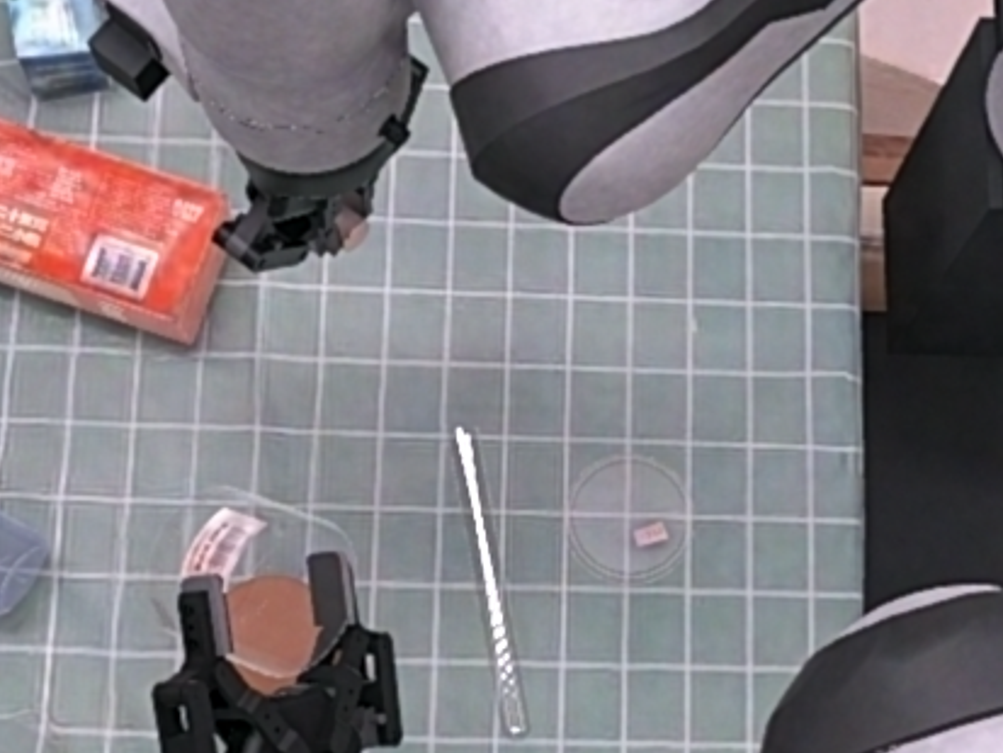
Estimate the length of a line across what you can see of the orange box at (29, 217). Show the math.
Real span ≈ 9.6 cm
Edge pixels: (8, 284), (55, 138)
Span in pixels = √((55 − 8)² + (284 − 138)²) = 153 px
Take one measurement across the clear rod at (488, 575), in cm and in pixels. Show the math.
Real span ≈ 19.7 cm
Edge pixels: (461, 427), (519, 742)
Span in pixels = √((519 − 461)² + (742 − 427)²) = 320 px
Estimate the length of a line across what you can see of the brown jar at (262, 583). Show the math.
Real span ≈ 9.9 cm
Edge pixels: (153, 540), (346, 617)
Span in pixels = √((346 − 153)² + (617 − 540)²) = 208 px
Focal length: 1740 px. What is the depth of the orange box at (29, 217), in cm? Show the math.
Distance from the camera = focal length × real span / span in pixels = 1740 × 9.6 / 153 = 109.2 cm
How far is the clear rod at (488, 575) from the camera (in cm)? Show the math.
Distance from the camera = focal length × real span / span in pixels = 1740 × 19.7 / 320 = 107.1 cm
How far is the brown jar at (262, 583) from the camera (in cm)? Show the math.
Distance from the camera = focal length × real span / span in pixels = 1740 × 9.9 / 208 = 82.8 cm
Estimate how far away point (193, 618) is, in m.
0.80
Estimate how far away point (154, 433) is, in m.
1.07
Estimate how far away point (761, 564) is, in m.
1.09
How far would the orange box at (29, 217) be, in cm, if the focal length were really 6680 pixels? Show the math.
Distance from the camera = focal length × real span / span in pixels = 6680 × 9.6 / 153 = 419.1 cm
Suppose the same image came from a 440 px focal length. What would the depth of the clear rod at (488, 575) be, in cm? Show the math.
Distance from the camera = focal length × real span / span in pixels = 440 × 19.7 / 320 = 27.1 cm
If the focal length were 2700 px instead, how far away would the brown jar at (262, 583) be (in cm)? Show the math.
Distance from the camera = focal length × real span / span in pixels = 2700 × 9.9 / 208 = 128.5 cm
